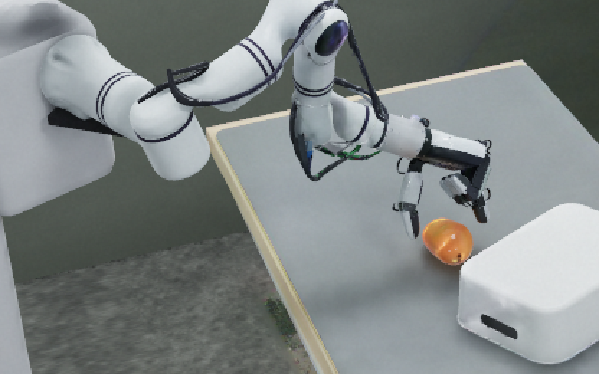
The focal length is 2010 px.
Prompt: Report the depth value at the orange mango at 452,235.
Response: Approx. 304 centimetres.

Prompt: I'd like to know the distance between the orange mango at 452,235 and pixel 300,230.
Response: Approx. 28 centimetres.

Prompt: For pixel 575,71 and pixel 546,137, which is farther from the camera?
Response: Pixel 575,71.

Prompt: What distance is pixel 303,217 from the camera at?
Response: Approx. 323 centimetres.

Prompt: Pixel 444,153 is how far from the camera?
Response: Approx. 298 centimetres.

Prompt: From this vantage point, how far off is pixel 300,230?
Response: Approx. 320 centimetres.

